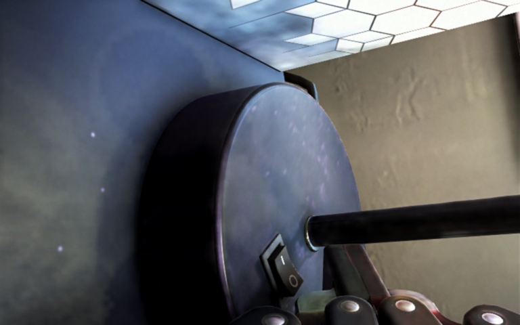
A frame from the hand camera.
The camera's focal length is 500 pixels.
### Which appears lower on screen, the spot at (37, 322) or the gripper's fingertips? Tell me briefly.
The spot at (37, 322) is lower in the photo.

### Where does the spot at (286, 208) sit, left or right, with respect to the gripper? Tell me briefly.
Left.

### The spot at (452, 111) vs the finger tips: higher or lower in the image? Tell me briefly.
In the image, the spot at (452, 111) appears higher than the finger tips.

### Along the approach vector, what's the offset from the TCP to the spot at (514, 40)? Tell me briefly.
Roughly 15.2 centimetres.

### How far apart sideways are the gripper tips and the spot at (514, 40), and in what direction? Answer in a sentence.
It's 13.1 centimetres right.

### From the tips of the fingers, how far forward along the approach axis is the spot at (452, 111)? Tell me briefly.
16.4 centimetres from the fingertips.

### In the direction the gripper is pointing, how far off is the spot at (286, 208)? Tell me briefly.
About 1.8 centimetres.

